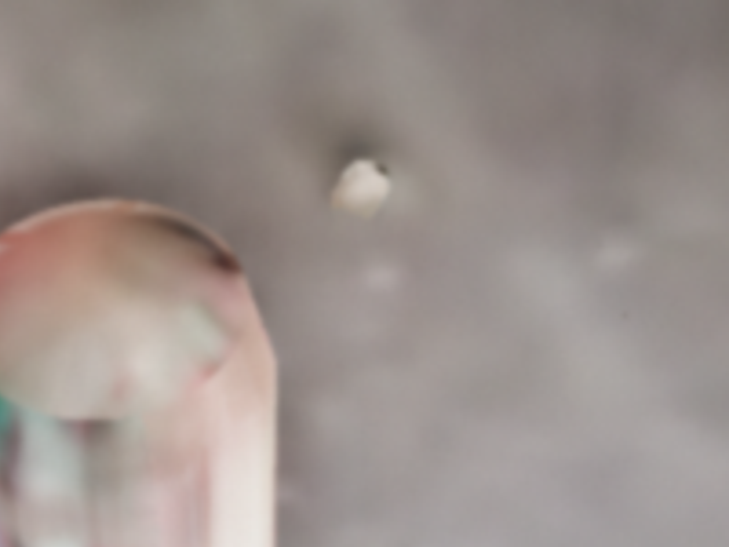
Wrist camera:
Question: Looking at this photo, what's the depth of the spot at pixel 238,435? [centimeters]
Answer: Around 9.8 cm.

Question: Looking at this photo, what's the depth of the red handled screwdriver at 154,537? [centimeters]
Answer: Around 9.8 cm.

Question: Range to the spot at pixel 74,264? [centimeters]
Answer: Around 9.5 cm.

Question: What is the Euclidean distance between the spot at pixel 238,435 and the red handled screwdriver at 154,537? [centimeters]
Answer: Around 0.9 cm.

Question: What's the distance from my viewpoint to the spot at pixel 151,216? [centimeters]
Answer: Around 10.0 cm.

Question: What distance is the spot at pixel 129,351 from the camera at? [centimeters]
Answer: Around 9.1 cm.

